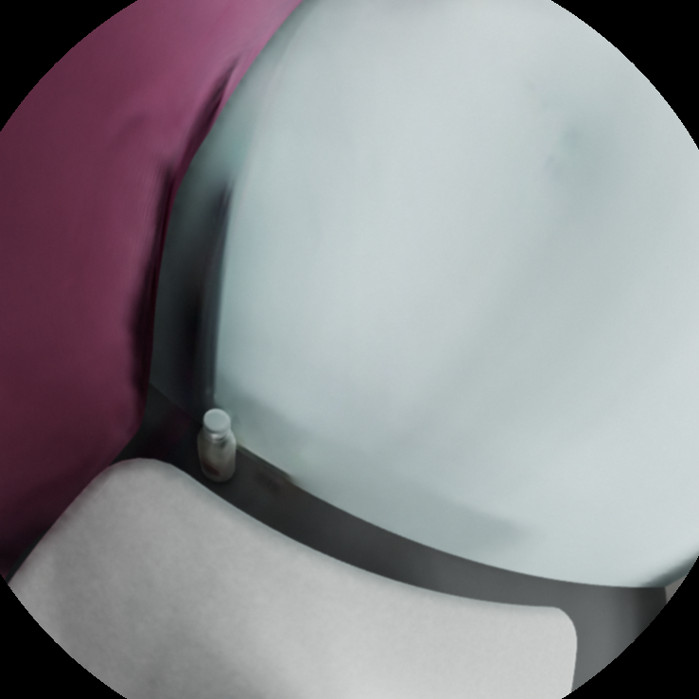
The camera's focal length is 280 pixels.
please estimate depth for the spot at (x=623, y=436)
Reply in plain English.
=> It's roughly 196 millimetres from the lens.
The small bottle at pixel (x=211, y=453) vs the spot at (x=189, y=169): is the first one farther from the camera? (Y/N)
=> Y
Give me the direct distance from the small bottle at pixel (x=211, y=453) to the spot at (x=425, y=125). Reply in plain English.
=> Roughly 422 millimetres.
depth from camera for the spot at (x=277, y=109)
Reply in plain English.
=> That's 162 millimetres.
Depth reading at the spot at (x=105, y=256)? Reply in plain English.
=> That's 122 millimetres.
